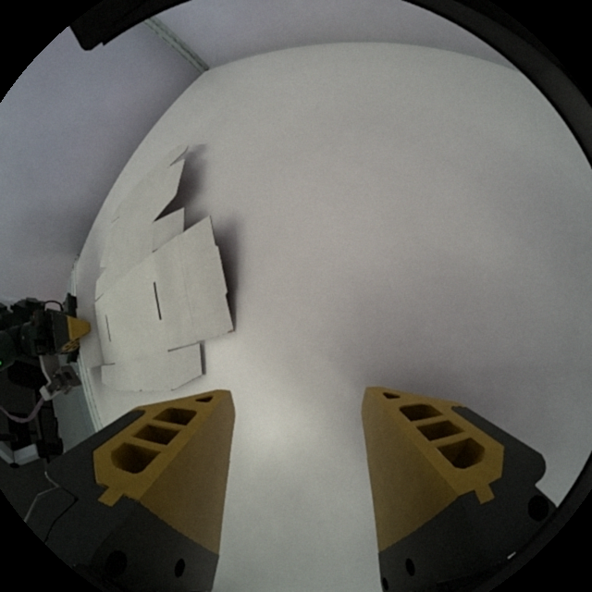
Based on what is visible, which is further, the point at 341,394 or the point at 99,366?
the point at 99,366

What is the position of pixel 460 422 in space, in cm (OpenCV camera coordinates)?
(4.4, 3.4, 4.9)

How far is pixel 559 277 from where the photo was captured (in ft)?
0.27

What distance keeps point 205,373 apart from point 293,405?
0.08 m

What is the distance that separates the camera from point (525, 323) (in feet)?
0.29

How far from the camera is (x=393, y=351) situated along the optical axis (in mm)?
122

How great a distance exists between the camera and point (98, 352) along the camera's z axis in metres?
0.28

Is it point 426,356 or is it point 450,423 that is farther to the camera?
point 426,356

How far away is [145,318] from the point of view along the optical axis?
21.9 centimetres

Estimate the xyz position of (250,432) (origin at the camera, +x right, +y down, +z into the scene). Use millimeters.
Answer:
(-32, 95, 150)

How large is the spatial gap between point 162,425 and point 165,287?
181mm

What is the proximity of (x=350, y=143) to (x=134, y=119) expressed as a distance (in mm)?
729

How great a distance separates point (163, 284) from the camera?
0.21 m

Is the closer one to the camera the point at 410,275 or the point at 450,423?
the point at 450,423

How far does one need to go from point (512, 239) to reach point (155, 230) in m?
0.30

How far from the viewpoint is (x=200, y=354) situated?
0.18 meters

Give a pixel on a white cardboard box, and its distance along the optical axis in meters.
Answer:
[137, 363], 0.228 meters

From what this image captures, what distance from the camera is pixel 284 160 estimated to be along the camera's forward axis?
0.633 ft
